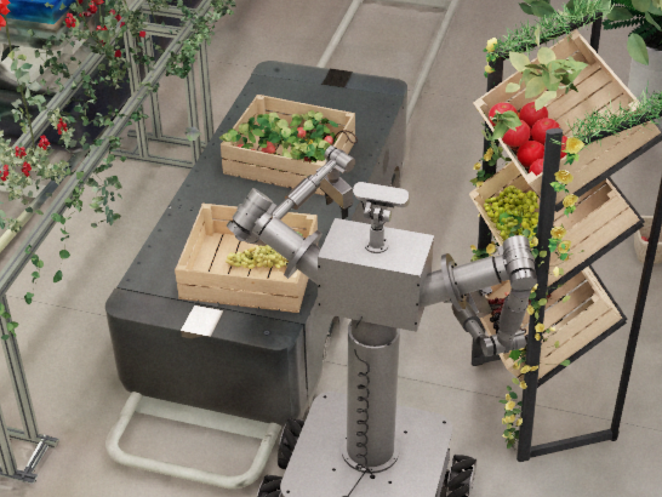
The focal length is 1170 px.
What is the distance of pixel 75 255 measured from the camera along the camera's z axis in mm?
5085

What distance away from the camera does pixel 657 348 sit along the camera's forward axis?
4.638 metres

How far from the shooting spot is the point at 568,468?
418.0cm

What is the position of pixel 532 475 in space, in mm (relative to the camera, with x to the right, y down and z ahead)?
(713, 804, 4155)

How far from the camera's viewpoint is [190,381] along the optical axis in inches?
165.17

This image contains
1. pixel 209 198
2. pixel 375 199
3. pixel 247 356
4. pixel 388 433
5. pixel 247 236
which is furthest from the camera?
pixel 209 198

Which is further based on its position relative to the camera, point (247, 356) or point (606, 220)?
point (247, 356)

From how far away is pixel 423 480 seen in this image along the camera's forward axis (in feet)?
12.384

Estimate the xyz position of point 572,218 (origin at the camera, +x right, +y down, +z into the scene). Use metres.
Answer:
(0.783, -0.096, 3.798)

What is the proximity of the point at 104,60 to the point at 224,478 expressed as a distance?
2.430 metres

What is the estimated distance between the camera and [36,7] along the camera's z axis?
526.5 centimetres

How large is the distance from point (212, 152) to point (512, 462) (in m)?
1.758

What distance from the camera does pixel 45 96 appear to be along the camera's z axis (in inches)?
211.92

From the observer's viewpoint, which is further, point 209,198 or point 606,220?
point 209,198

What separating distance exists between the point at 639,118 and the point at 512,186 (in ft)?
2.488

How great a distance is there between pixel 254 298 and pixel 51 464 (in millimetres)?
954

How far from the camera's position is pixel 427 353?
15.159ft
